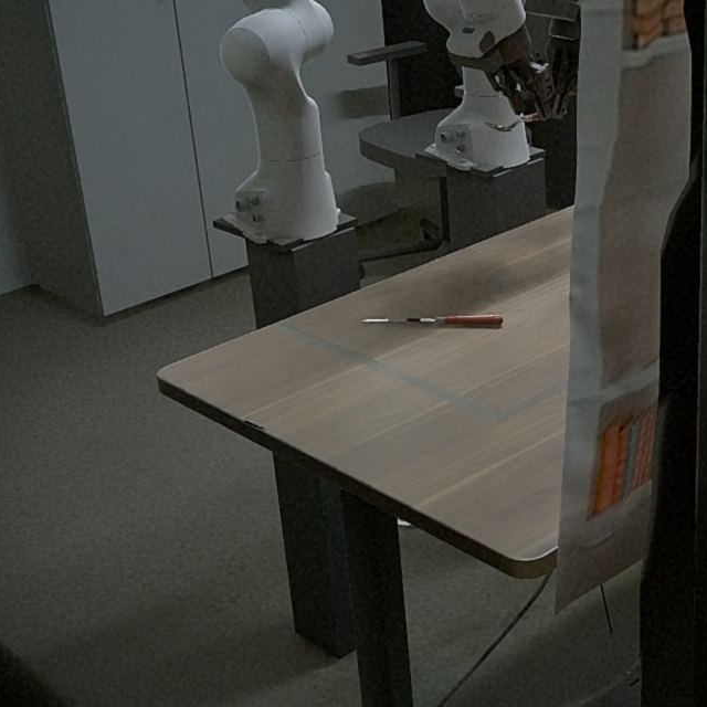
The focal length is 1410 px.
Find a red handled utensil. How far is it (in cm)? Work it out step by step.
Pixel: (484, 320)
Edges: (366, 319), (502, 319)
Size in the image = 502 - 366 = 136 px
True size: about 21.0 cm
Depth = focal length * true size / size in the image = 1410 * 21.0 / 136 = 217.7 cm
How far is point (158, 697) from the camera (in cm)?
271.8
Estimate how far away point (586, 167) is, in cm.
137.0
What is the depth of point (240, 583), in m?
3.055
